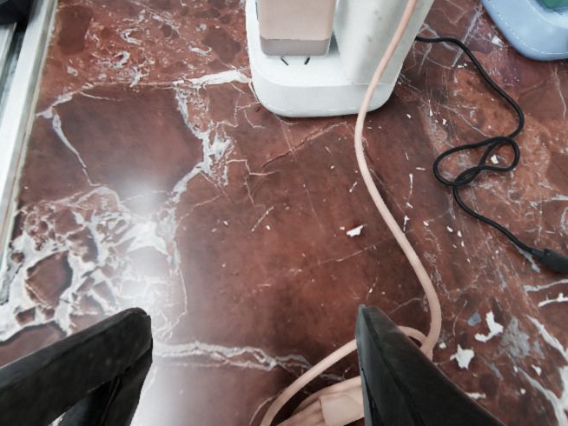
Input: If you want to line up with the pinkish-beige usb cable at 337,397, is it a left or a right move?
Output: Right, no doubt.
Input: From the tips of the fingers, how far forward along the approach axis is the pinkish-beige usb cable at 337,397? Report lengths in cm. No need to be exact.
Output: 3 cm more.
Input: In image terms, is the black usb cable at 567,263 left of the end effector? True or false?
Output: False.
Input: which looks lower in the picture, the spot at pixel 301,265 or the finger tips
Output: In the picture, the finger tips appear lower than the spot at pixel 301,265.
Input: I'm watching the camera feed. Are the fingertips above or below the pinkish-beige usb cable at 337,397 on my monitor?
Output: In the picture, the fingertips are above the pinkish-beige usb cable at 337,397.
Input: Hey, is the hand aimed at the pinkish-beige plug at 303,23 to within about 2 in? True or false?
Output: False.
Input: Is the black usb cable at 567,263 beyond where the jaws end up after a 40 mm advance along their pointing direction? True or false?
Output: True.
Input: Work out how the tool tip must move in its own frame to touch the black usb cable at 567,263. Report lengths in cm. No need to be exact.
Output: You'd move 16 cm right, 4 cm down and 8 cm forward.
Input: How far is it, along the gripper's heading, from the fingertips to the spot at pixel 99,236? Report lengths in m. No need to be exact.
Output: The spot at pixel 99,236: 0.08 m.
